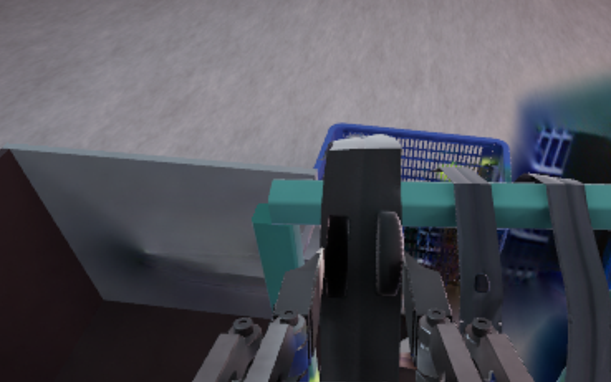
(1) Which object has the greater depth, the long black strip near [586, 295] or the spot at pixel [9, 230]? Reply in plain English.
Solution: From the camera's viewpoint, the farther of the long black strip near [586, 295] and the spot at pixel [9, 230] is the spot at pixel [9, 230].
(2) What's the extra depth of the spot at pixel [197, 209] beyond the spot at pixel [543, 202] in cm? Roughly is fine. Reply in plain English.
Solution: The depth of the spot at pixel [197, 209] exceeds that of the spot at pixel [543, 202] by 62 centimeters.
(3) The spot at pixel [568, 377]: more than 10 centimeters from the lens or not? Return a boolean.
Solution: true
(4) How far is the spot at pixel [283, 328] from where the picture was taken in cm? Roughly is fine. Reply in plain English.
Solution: Relative to the camera, the spot at pixel [283, 328] sits at a depth of 13 centimeters.
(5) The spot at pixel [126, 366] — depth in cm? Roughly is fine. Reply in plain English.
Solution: From where the picture was taken, the spot at pixel [126, 366] is about 118 centimeters away.
